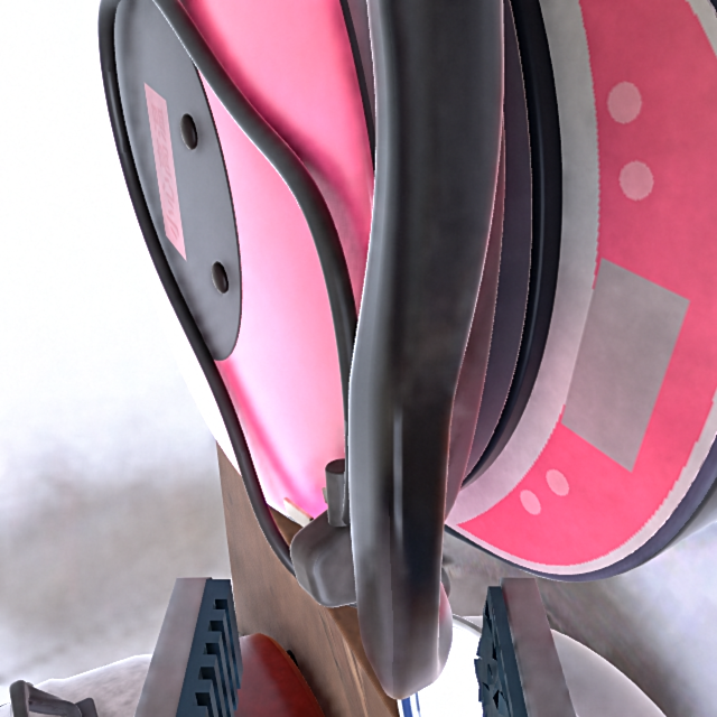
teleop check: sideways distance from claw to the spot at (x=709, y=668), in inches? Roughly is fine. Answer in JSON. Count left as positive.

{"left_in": -5}

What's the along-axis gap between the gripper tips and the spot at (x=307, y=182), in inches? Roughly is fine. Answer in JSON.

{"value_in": 4}

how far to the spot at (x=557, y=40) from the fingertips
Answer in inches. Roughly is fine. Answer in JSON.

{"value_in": 6}

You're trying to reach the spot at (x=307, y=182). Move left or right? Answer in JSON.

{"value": "left"}

